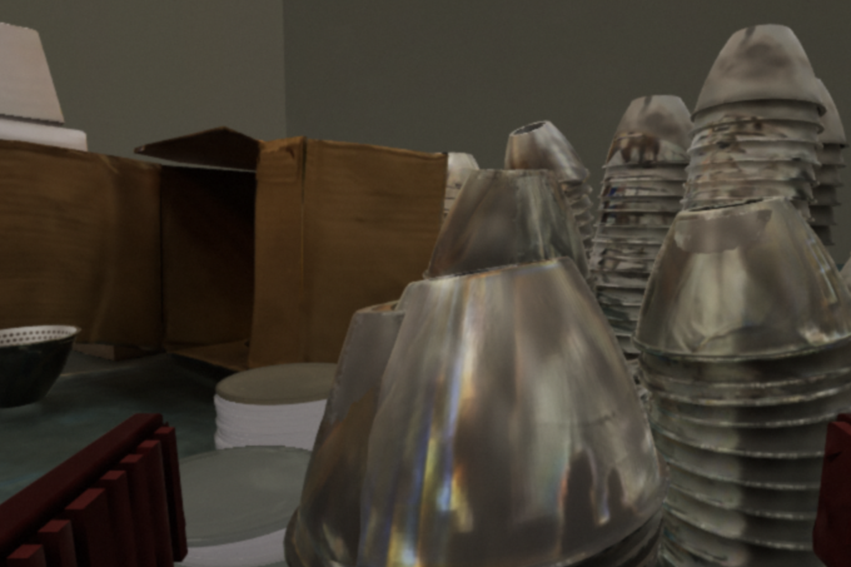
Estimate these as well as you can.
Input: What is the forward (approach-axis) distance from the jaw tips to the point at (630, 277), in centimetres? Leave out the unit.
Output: 33.4
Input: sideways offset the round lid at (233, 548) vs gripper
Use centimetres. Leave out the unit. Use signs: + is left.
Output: 8.5
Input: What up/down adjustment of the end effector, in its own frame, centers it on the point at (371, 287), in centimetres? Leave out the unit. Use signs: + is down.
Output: 3.7
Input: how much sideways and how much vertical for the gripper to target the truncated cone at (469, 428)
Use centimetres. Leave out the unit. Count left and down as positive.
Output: (0.4, -0.5)
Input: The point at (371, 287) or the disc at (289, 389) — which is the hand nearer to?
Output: disc at (289, 389)
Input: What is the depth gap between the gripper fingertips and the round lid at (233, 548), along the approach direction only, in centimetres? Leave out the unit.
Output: 10.0
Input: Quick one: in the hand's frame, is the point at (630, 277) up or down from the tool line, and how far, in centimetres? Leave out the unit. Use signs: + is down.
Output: 3.3
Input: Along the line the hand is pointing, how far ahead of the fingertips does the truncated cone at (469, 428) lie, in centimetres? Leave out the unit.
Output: 0.8
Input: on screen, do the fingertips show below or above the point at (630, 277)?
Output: below
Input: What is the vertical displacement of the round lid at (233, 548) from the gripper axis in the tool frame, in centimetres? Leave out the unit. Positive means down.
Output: 8.2
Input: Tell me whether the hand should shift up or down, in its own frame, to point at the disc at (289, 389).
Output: down
